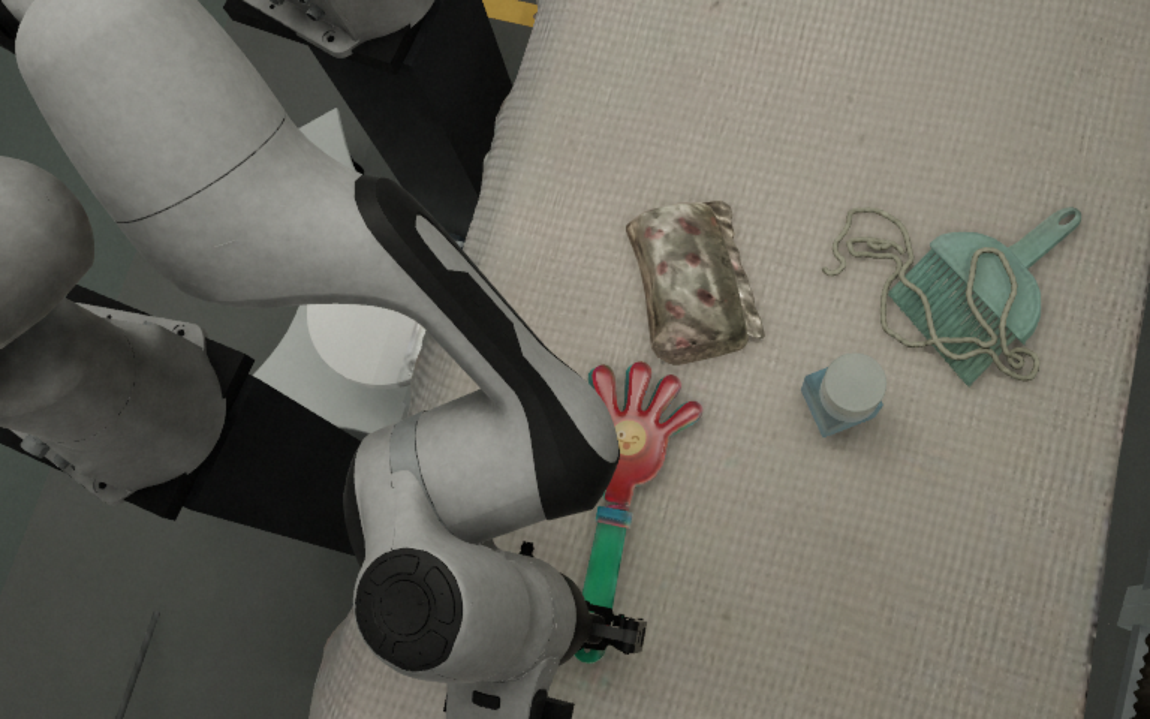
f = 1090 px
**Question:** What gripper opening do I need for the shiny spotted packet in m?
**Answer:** 0.096 meters

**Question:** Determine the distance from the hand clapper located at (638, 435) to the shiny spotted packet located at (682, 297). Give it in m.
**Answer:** 0.131 meters

